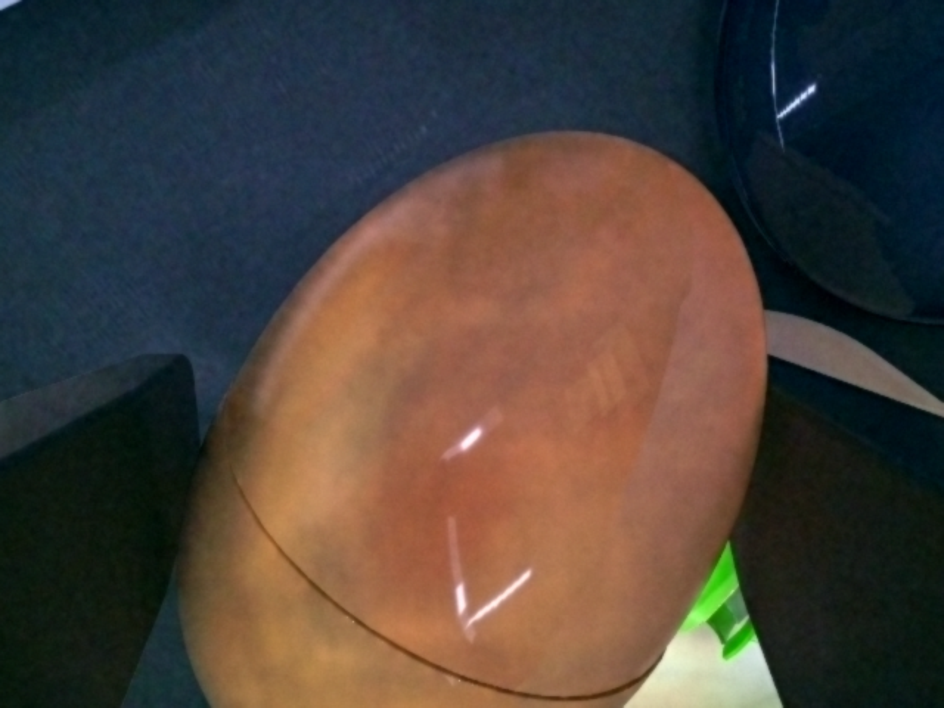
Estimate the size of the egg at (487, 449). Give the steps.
Actual size ≈ 3.8 cm
Edge pixels: (385, 635), (654, 150)
Size in the image = √((654 - 385)² + (635 - 150)²) = 555 px
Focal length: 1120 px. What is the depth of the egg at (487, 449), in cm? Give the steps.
Distance = focal length · actual size / size in the image = 1120 · 3.8 / 555 = 7.7 cm
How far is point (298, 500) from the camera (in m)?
0.08
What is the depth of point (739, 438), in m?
0.08
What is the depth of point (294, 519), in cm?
7.7
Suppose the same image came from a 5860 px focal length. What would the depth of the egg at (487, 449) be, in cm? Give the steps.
Distance = focal length · actual size / size in the image = 5860 · 3.8 / 555 = 40.1 cm
